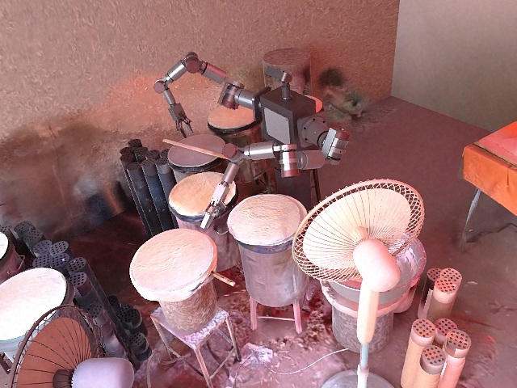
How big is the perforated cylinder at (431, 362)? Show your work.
Actual size ≈ 12.4 cm
Edges: (428, 373), (436, 346)
Size in pixels = √((436 − 428)² + (373 − 346)²) = 28 px
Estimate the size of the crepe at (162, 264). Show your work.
Actual size ≈ 37.8 cm
Edges: (134, 279), (209, 241)
Size in pixels = √((209 − 134)² + (279 − 241)²) = 84 px
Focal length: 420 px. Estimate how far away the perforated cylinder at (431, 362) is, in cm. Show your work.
Distance from the camera = focal length × actual size ÷ size in pixels = 420 × 12.4 ÷ 28 = 186.0 cm
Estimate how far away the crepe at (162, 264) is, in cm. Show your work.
Distance from the camera = focal length × actual size ÷ size in pixels = 420 × 37.8 ÷ 84 = 189.0 cm
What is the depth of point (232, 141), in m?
2.99
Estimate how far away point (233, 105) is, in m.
2.47
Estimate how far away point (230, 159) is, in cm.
182.5
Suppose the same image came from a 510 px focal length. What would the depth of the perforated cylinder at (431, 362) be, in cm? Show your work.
Distance from the camera = focal length × actual size ÷ size in pixels = 510 × 12.4 ÷ 28 = 225.9 cm
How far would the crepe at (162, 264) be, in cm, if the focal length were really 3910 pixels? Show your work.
Distance from the camera = focal length × actual size ÷ size in pixels = 3910 × 37.8 ÷ 84 = 1759.5 cm
